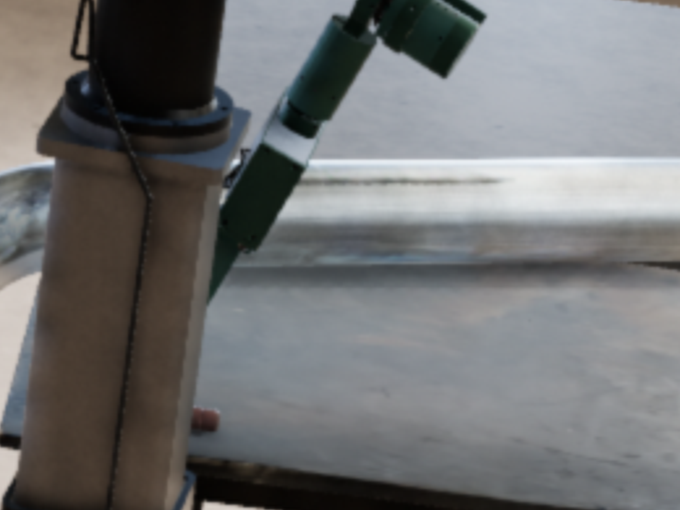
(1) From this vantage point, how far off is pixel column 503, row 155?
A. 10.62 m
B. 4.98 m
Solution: B.
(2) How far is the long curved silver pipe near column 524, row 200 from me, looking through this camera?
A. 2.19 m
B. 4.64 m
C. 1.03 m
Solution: B.
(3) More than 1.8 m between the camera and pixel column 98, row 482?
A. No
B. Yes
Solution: B.
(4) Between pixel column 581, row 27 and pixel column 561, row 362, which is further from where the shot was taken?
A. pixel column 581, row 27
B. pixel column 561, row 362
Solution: A.
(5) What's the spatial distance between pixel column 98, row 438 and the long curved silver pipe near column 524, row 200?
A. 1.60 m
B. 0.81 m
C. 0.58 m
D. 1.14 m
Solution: B.
